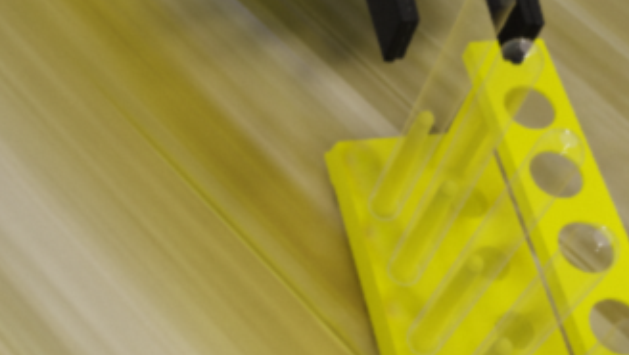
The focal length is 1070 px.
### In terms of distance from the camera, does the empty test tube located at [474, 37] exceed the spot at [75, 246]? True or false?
false

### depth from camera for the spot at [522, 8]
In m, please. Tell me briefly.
The spot at [522, 8] sits about 0.379 meters away.

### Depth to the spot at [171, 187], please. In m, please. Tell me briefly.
It's 0.475 meters away.

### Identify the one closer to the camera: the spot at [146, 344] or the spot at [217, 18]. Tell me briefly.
Going with the spot at [146, 344].

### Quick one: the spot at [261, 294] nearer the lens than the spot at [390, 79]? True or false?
true

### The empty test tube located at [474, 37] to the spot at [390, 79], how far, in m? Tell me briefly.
It comes to 0.172 meters.

